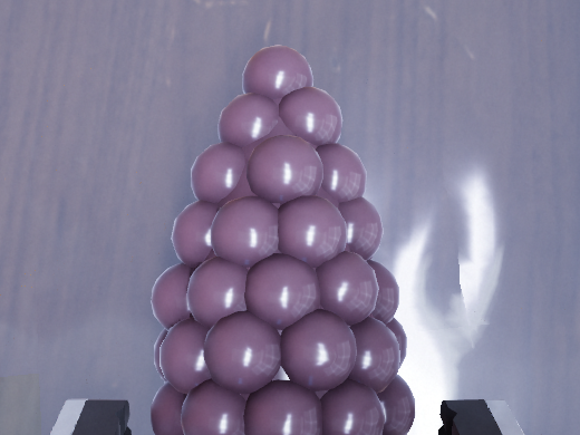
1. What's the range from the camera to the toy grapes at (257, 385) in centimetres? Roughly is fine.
14cm
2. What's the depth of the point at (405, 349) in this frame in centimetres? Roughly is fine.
17cm
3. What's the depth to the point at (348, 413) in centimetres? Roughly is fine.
14cm
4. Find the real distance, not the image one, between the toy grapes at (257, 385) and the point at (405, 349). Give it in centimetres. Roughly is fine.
4cm
